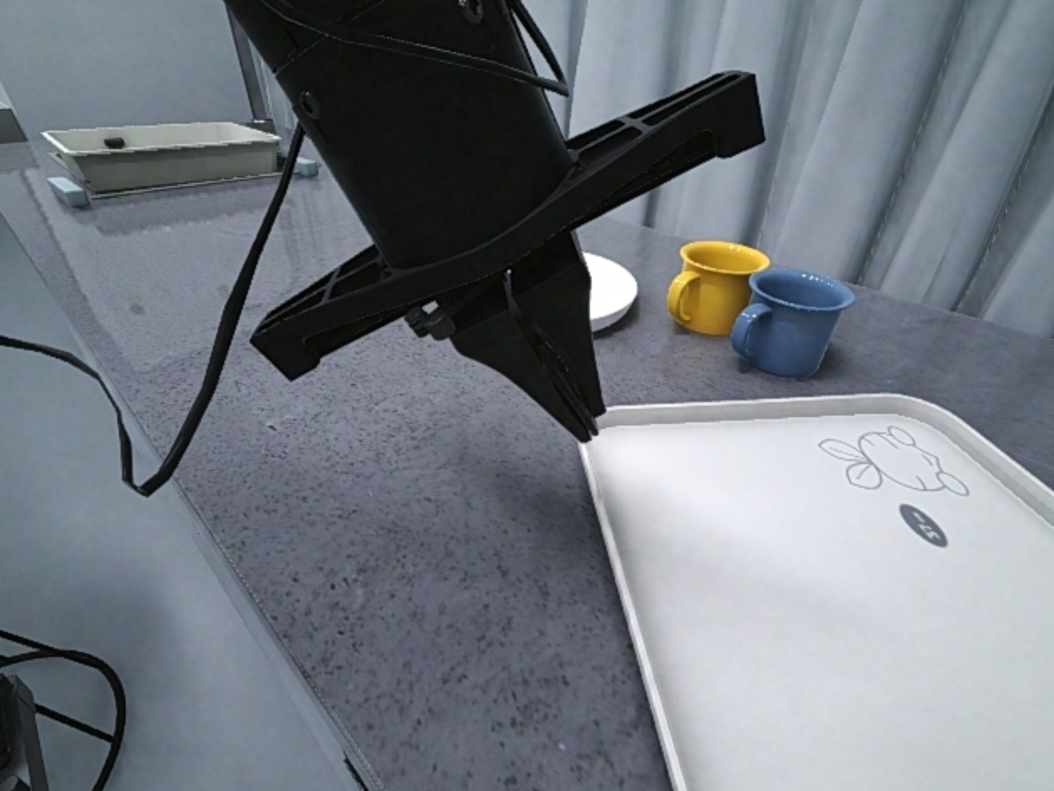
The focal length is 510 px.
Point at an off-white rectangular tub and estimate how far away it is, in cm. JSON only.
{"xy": [155, 163], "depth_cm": 81.7}
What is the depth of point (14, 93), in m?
1.096
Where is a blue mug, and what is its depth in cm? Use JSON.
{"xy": [806, 317], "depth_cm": 37.4}
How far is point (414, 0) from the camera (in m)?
0.101
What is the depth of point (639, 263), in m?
0.602
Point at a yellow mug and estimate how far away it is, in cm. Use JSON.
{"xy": [709, 272], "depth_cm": 42.9}
